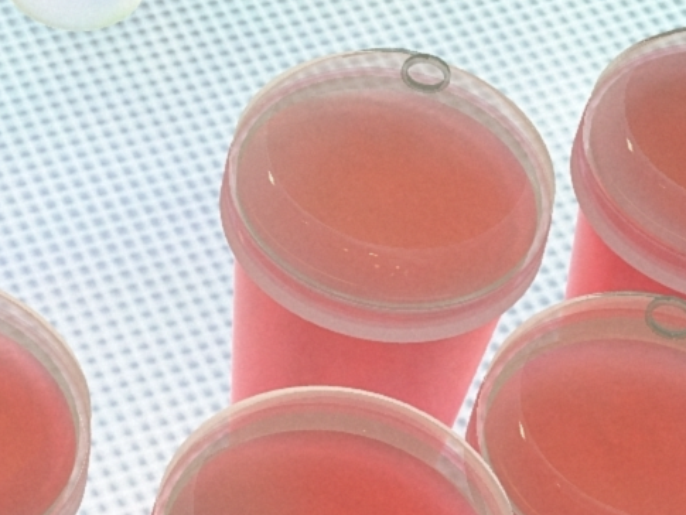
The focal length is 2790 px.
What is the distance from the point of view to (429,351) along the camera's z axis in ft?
2.50

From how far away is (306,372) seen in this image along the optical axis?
77.6 cm

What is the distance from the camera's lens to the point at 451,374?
782 mm

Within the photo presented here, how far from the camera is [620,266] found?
79.0cm

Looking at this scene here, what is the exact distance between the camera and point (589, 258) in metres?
0.81

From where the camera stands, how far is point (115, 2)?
3.428 ft
